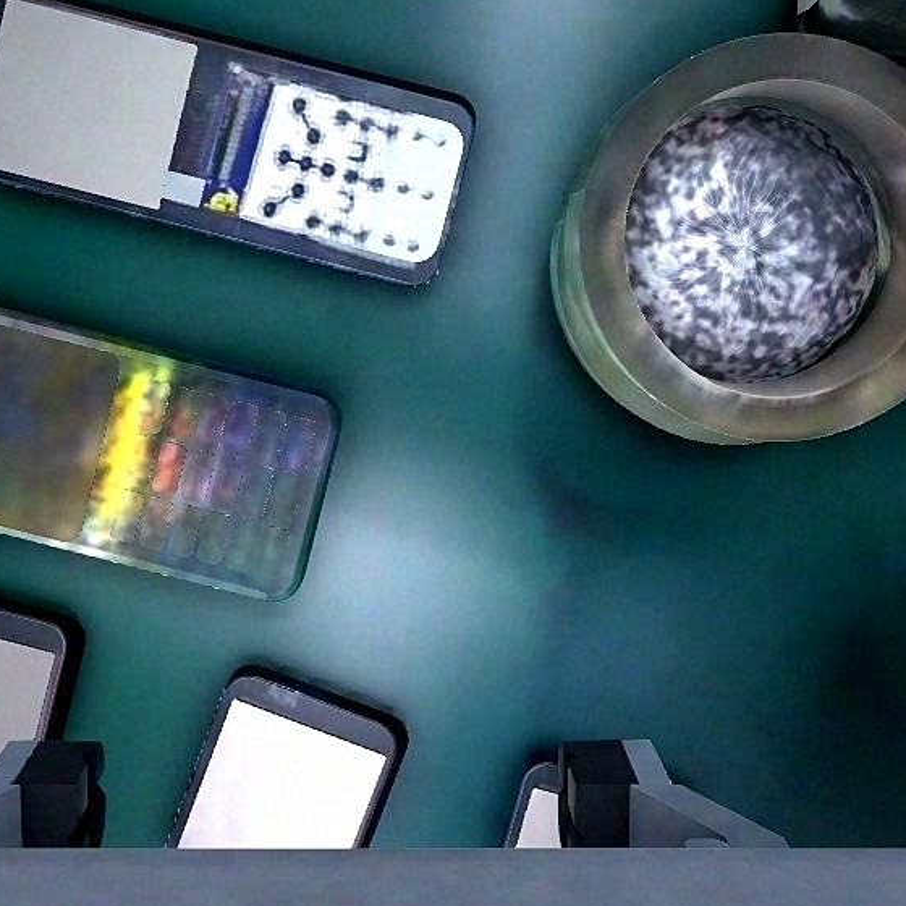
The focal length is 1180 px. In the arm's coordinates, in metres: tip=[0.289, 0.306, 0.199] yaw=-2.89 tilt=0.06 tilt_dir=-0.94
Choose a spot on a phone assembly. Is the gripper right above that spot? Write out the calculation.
Phone assembly: at (206, 157)
Going straight down, the gripper lands at: (365, 578)
Error right in the picture ≈ -0.040 m
Error up in the picture ≈ 0.111 m
Picture right, in the arm's axes = (cos(yaw), sin(yaw)) = (cos(-2.89), sin(-2.89)) = (-0.969, -0.249)
Picture up, in the arm's axes = (-sin(yaw), cos(yaw)) = (0.249, -0.969)
Move = error right × picture right + error up × picture up = -0.040 × (-0.969, -0.249) + 0.111 × (0.249, -0.969) = (0.066, -0.098) m
Goal = tip + move = (0.289, 0.306) + (0.066, -0.098) = (0.355, 0.208) m
Length of the move = √(0.066² + (-0.098)²) = 0.118 m
Lined up (within 0.02 m)? 0.118 ≥ 0.02, so no
